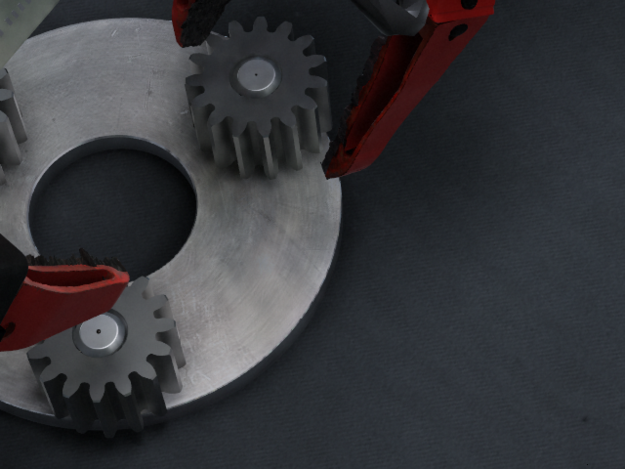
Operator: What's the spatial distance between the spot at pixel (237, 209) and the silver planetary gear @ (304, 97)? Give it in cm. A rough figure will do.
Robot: 4 centimetres
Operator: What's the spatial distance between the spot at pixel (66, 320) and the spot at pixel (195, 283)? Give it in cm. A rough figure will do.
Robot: 10 centimetres
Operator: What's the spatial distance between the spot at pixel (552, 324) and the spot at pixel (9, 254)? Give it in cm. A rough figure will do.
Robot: 20 centimetres
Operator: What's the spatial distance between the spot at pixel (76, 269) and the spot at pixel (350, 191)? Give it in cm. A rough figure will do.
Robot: 13 centimetres
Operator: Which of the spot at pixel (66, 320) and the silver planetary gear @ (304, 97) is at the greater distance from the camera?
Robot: The silver planetary gear @ (304, 97)
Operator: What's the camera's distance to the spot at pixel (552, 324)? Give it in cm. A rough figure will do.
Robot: 69 centimetres
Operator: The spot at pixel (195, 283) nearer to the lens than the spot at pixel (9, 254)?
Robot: No
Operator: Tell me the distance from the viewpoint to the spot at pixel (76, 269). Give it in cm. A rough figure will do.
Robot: 60 centimetres
